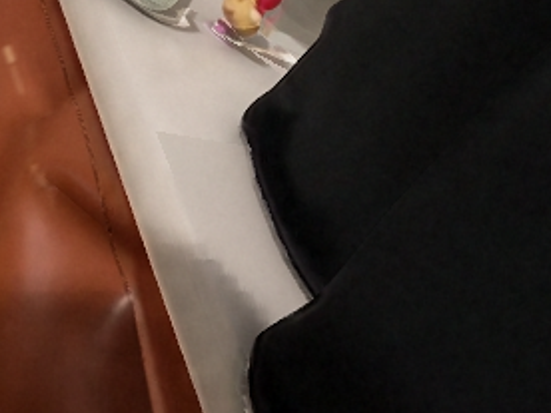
Seen from the camera, pixel (430, 132) lies at a depth of 0.27 m.
The distance from the camera to pixel (372, 270) comes out to 0.21 m.
Of pixel (410, 374) and pixel (34, 278), the camera is closer to pixel (410, 374).
